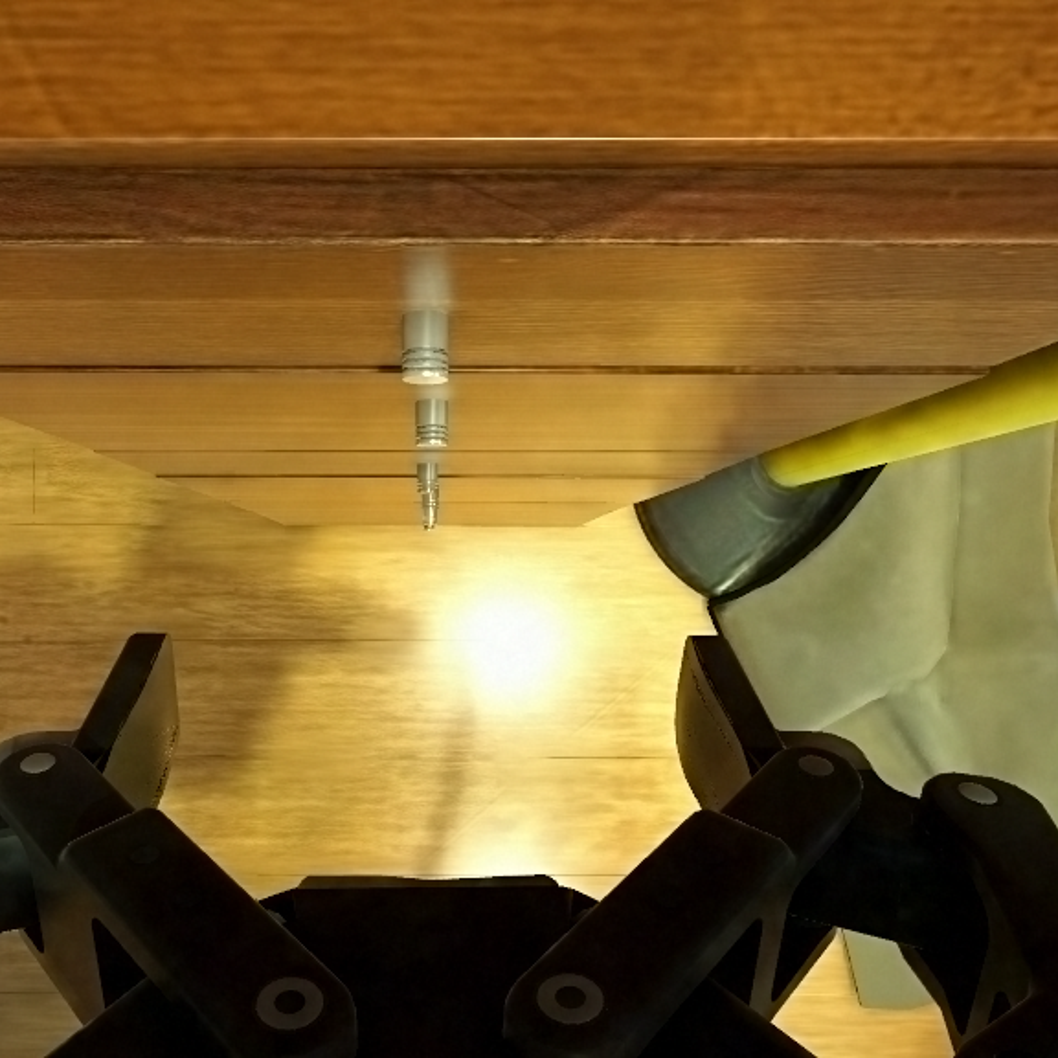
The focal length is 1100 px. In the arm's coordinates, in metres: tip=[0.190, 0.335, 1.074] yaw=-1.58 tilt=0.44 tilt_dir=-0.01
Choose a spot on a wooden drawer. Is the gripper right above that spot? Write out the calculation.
Wooden drawer: at (777, 243)
Where the gripper would land: (435, 587)
Gap right in the image ≈ 0.068 m
Gap up in the image ≈ 0.079 m
Image right, in the arm's axes = (cos(yaw), sin(yaw)) = (cos(-1.58), sin(-1.58)) = (-0.009, -1.000)
Image up, in the arm's axes = (-sin(yaw), cos(yaw)) = (1.000, -0.009)
Move = gap right · image right + gap up · image up = 0.068 · (-0.009, -1.000) + 0.079 · (1.000, -0.009) = (0.078, -0.069) m
Goal = tip + move = (0.190, 0.335) + (0.078, -0.069) = (0.268, 0.266) m
Length of the move = √(0.078² + (-0.069)²) = 0.104 m
Lined up (within 0.02 m)? 0.104 ≥ 0.02, so no
